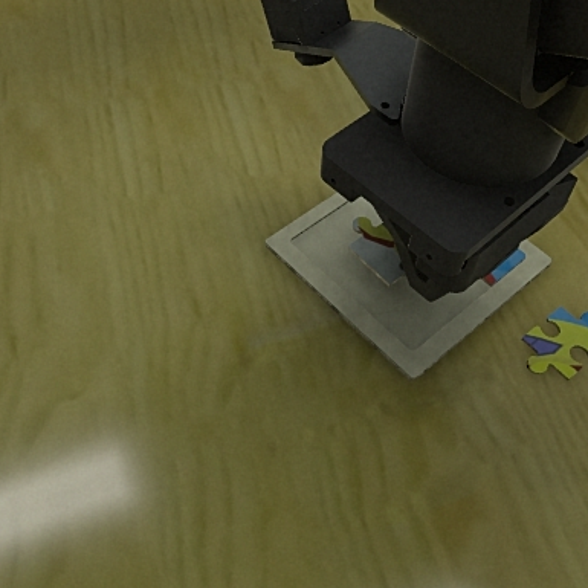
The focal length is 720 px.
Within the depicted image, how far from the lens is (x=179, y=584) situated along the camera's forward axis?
11.39 inches

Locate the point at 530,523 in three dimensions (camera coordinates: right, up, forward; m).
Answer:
(0.103, -0.099, 0.310)

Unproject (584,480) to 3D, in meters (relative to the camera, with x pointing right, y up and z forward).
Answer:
(0.130, -0.084, 0.322)

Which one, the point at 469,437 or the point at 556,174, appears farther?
the point at 469,437

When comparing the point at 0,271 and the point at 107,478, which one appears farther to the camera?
the point at 0,271

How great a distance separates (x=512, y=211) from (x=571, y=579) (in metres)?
0.16

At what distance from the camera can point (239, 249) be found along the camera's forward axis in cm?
38.8

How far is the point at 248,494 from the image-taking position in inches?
12.28

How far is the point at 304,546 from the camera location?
0.30 m

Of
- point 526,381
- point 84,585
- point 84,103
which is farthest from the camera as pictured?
point 84,103

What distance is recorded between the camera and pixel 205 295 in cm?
37.0

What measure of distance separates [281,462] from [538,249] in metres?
0.18

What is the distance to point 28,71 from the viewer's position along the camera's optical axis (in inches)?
18.17

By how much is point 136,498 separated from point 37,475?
45 millimetres

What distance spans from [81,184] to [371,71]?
0.670ft

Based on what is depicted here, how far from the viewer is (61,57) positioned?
47.1 cm

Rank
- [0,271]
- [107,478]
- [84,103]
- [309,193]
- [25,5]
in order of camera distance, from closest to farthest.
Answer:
[107,478] < [0,271] < [309,193] < [84,103] < [25,5]

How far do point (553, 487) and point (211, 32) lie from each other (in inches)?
14.06

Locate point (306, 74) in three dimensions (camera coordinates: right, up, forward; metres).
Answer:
(0.008, 0.142, 0.471)

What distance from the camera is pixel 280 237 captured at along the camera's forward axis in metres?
0.39

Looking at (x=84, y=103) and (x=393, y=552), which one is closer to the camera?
(x=393, y=552)

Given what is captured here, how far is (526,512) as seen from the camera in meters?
0.31
